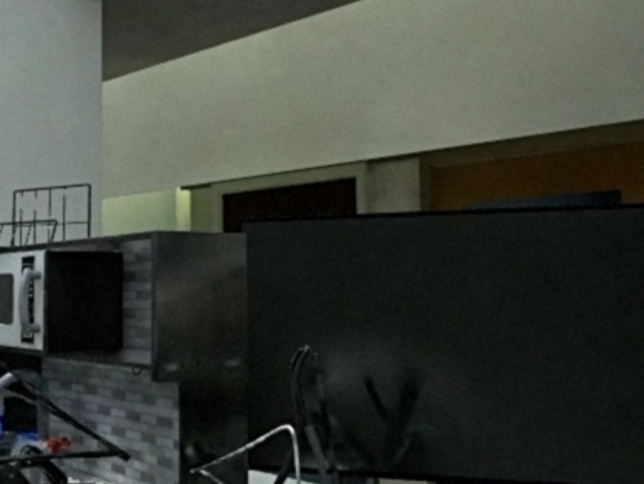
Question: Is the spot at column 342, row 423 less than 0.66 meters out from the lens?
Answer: nope

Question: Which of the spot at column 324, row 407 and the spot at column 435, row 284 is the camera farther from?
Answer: the spot at column 435, row 284

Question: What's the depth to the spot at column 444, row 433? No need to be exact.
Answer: 1.3 meters

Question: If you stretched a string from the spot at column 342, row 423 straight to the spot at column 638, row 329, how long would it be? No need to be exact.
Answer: 0.4 meters

